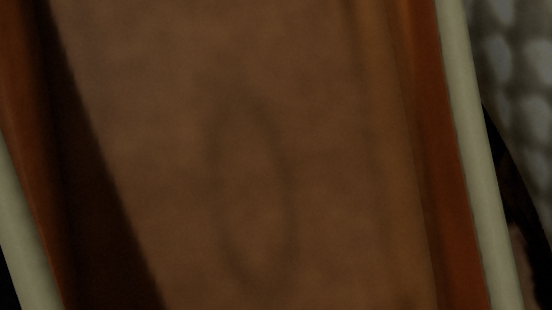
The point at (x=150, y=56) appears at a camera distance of 100 mm.
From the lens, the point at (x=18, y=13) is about 95 mm away.
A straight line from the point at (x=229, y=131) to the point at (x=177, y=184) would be 12 mm long.
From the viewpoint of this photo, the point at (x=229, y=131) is 101 mm away.
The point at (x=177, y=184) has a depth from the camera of 99 mm.
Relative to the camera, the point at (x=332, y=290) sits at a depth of 102 mm.
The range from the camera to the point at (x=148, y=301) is 97 mm.
